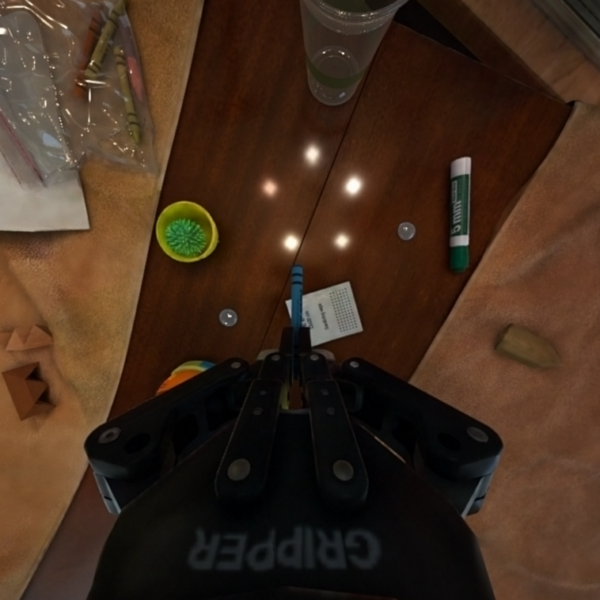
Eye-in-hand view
Q1. Tell me the distance from the camera to the olive-green block near (534,355). Use millimetres. Tell me briefly.
A1. About 266 mm.

Q2. If you stretched a string from the green spiky ball near (187,232) straight to the surface at (347,375), how long would it be, in millimetres? Tell me briefly.
A2. It's about 214 mm.

Q3. Depth to the dark wooden block near (30,389), please. Use millimetres. Tell me briefly.
A3. Around 259 mm.

Q4. How far do you reckon the surface at (253,222) is from the light wooden block near (9,339), in millimetres? Tell me briefly.
A4. Somewhere around 310 mm.

Q5. What is the distance between the camera and the green spiky ball near (187,232), in millimetres? Tell me briefly.
A5. It's 231 mm away.

Q6. Is the light wooden block near (9,339) less than 500 mm from the camera?
A6. yes

